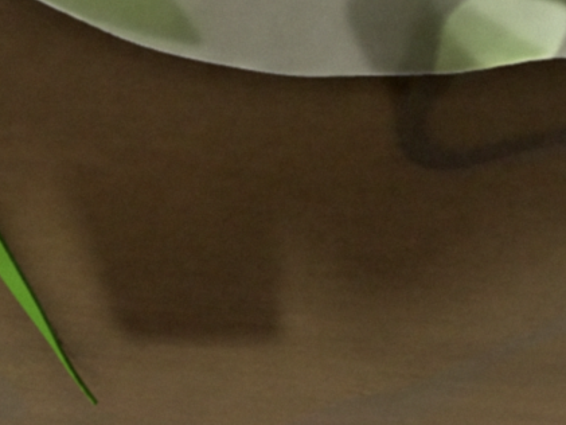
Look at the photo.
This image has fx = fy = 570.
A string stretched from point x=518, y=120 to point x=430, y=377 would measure 82 millimeters.
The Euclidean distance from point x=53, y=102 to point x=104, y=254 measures 39 millimeters.
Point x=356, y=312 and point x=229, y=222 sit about 44 millimeters from each other.
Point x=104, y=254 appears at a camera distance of 149 millimeters.
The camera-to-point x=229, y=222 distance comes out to 143 millimeters.
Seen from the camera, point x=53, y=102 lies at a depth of 129 millimeters.
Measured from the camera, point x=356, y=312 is 157 millimeters away.
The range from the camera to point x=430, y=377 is 170 millimeters.
